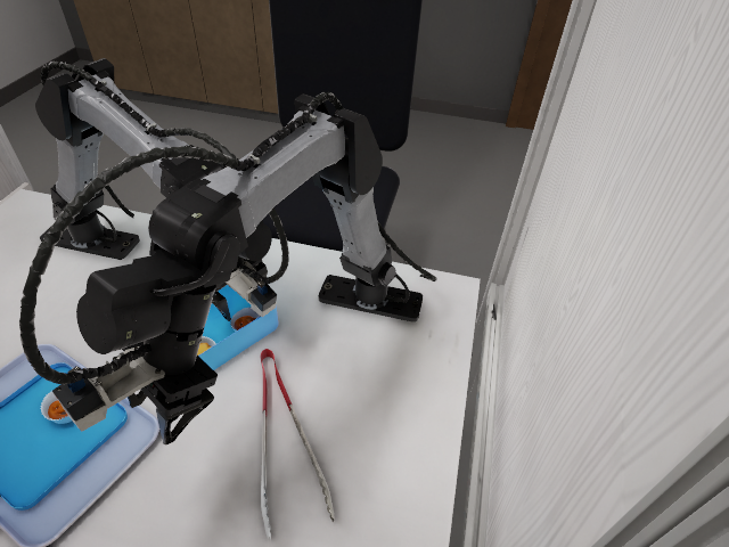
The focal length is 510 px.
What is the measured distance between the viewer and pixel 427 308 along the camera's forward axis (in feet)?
3.265

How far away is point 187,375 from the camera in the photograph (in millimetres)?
550

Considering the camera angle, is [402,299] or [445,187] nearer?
[402,299]

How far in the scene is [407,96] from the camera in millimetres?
1630

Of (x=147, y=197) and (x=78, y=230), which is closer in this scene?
(x=78, y=230)

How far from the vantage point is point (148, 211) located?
7.709ft

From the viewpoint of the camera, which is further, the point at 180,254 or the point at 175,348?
the point at 175,348

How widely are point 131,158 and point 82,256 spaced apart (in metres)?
0.776

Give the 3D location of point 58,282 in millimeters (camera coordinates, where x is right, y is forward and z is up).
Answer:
(-609, 1007, -17)

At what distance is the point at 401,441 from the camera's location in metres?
0.793

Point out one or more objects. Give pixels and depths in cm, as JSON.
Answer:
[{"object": "purple tray", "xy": [67, 500], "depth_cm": 70.8}]

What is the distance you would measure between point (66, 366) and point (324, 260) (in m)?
0.510

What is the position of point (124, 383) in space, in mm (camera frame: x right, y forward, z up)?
(-245, 516, -112)

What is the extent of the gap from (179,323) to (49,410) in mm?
441

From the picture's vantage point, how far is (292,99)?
173.0cm

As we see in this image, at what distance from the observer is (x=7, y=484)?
719 millimetres

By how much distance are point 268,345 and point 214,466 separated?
231 mm

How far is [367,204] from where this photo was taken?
743mm
